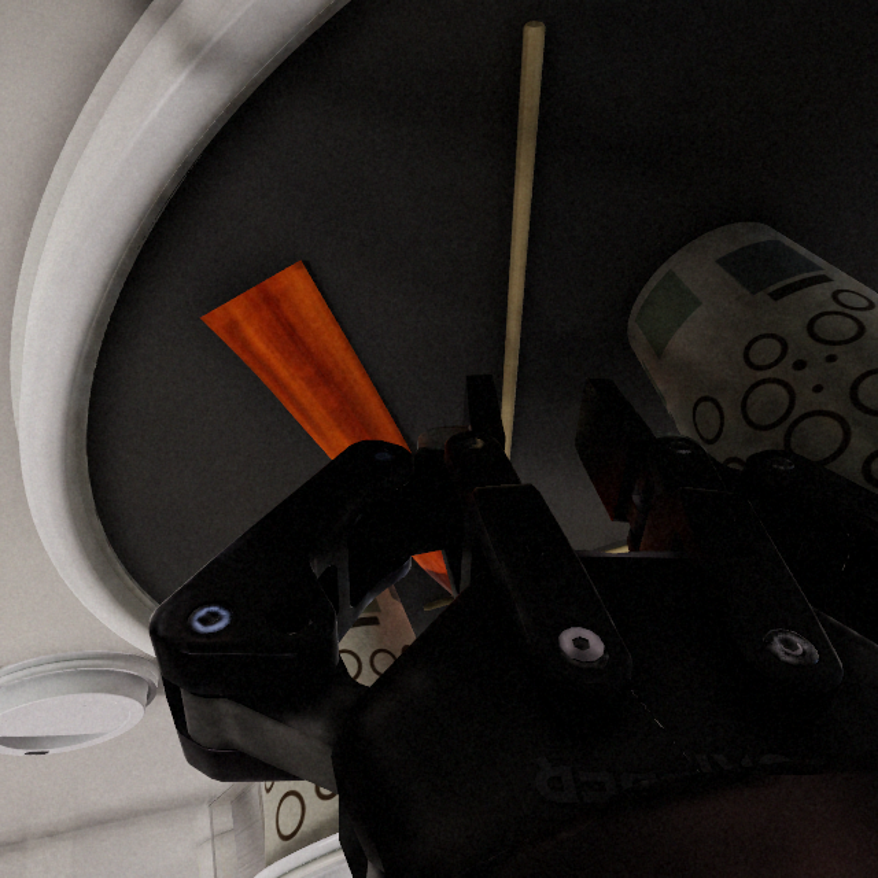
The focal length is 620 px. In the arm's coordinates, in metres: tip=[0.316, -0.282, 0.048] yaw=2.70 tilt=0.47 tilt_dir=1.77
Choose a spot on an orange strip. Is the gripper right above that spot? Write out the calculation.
Orange strip: pixel (303, 356)
Spot straight below the gripper: (481, 317)
Offset right in the image ≈ -0.057 m
Offset up in the image ≈ 0.002 m
Image right, in the arm's axes = (cos(yaw), sin(yaw)) = (cos(2.70), sin(2.70)) = (-0.904, 0.427)
Image up, in the arm's axes = (-sin(yaw), cos(yaw)) = (-0.427, -0.904)
Move = offset right × image right + offset up × image up = -0.057 × (-0.904, 0.427) + 0.002 × (-0.427, -0.904) = (0.051, -0.026) m
Goal = tip + move = (0.316, -0.282) + (0.051, -0.026) = (0.367, -0.308) m
Distance to move = √(0.051² + (-0.026)²) = 0.057 m
Lined up (within 0.02 m)? 0.057 ≥ 0.02, so no
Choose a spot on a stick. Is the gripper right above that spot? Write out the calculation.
Stick: pixel (528, 69)
Spot straight below the gripper: (481, 317)
Offset right in the image ≈ 0.002 m
Offset up in the image ≈ 0.073 m
Image right, in the arm's axes = (cos(yaw), sin(yaw)) = (cos(2.70), sin(2.70)) = (-0.904, 0.427)
Image up, in the arm's axes = (-sin(yaw), cos(yaw)) = (-0.427, -0.904)
Move = offset right × image right + offset up × image up = 0.002 × (-0.904, 0.427) + 0.073 × (-0.427, -0.904) = (-0.033, -0.065) m
Goal = tip + move = (0.316, -0.282) + (-0.033, -0.065) = (0.283, -0.347) m
Distance to move = √((-0.033)² + (-0.065)²) = 0.073 m
Lined up (within 0.02 m)? 0.073 ≥ 0.02, so no
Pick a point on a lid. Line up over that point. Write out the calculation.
Lid: pixel (117, 701)
Spot straight below the gripper: (481, 317)
Offset right in the image ≈ -0.177 m
Offset up in the image ≈ -0.216 m
Image right, in the arm's axes = (cos(yaw), sin(yaw)) = (cos(2.70), sin(2.70)) = (-0.904, 0.427)
Image up, in the arm's axes = (-sin(yaw), cos(yaw)) = (-0.427, -0.904)
Move = offset right × image right + offset up × image up = -0.177 × (-0.904, 0.427) + (-0.216) × (-0.427, -0.904) = (0.252, 0.120) m
Goal = tip + move = (0.316, -0.282) + (0.252, 0.120) = (0.568, -0.162) m
Distance to move = √(0.252² + 0.120²) = 0.279 m
Already lined up (within 0.02 m)? 0.279 ≥ 0.02, so no
